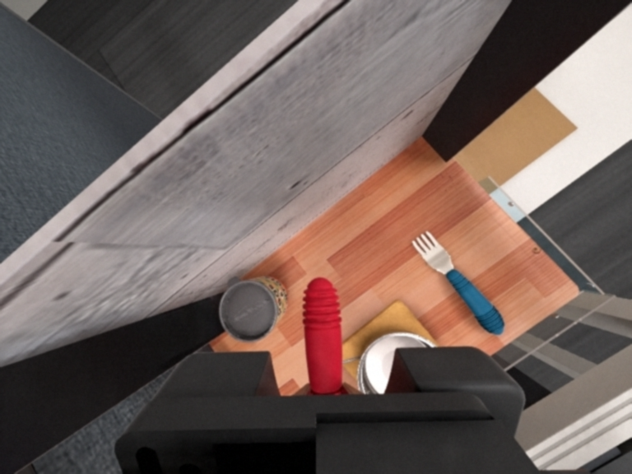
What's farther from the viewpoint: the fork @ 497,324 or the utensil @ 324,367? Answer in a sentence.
Looking at the fork @ 497,324 and the utensil @ 324,367, the one further back is the fork.
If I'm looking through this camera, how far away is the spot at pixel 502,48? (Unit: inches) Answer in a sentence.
From the viewpoint of this photo, the spot at pixel 502,48 is 5.9 in away.
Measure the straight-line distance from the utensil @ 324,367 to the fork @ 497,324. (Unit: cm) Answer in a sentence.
Measured in 3D, the distance from the utensil @ 324,367 to the fork @ 497,324 is 23.4 cm.
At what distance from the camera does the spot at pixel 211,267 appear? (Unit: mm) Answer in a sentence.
In this image, the depth of the spot at pixel 211,267 is roughly 188 mm.
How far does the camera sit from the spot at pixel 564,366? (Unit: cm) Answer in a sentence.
The camera sees the spot at pixel 564,366 at a depth of 52.5 cm.
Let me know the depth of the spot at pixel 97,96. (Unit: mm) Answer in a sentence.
The spot at pixel 97,96 has a depth from the camera of 568 mm.
